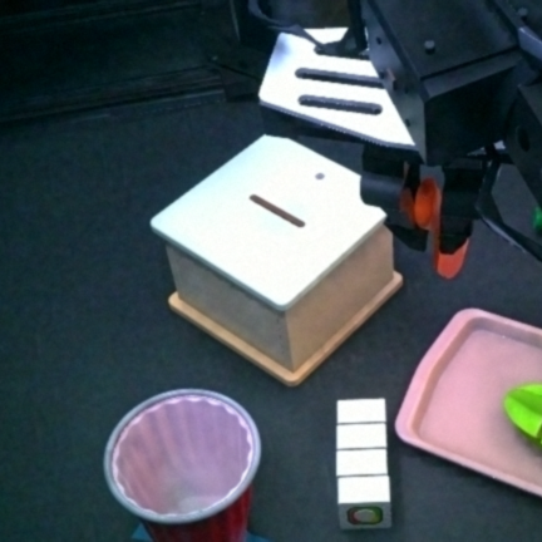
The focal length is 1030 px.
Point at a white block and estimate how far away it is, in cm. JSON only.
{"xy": [369, 466], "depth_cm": 75.1}
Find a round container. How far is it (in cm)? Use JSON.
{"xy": [192, 435], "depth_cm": 73.8}
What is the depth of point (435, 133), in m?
0.30
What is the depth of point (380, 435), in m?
0.77
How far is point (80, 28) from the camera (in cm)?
122.6
